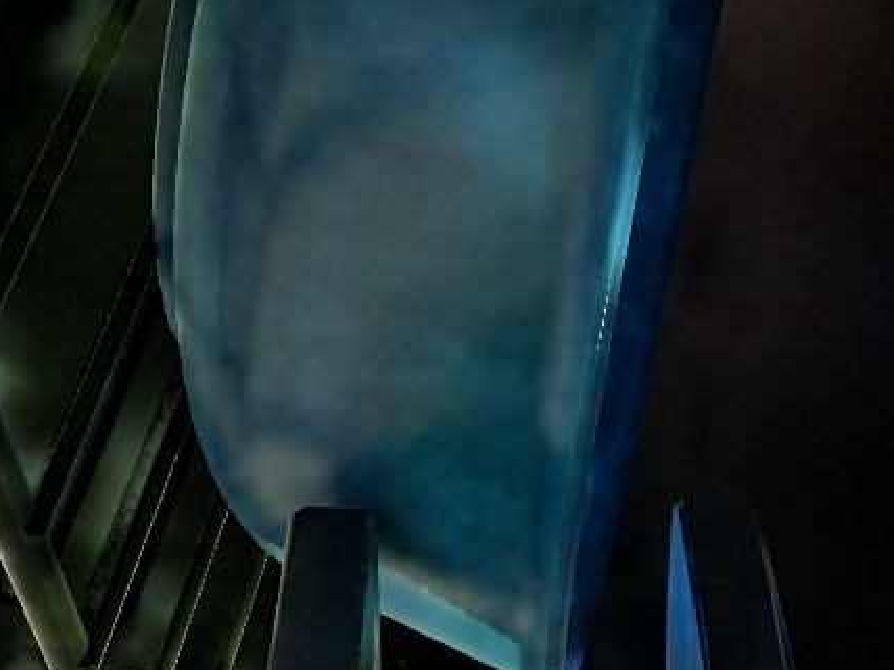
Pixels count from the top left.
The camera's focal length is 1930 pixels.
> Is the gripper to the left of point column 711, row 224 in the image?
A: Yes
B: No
A
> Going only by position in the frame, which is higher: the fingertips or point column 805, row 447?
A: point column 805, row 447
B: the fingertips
A
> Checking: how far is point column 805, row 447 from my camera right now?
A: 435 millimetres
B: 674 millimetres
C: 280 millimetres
C
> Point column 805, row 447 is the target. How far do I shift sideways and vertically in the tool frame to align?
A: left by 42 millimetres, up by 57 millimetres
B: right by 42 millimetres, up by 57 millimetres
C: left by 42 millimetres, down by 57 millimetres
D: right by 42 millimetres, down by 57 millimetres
D
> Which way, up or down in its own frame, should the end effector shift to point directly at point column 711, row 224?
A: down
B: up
A
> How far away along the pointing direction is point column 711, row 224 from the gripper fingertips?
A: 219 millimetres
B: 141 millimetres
B
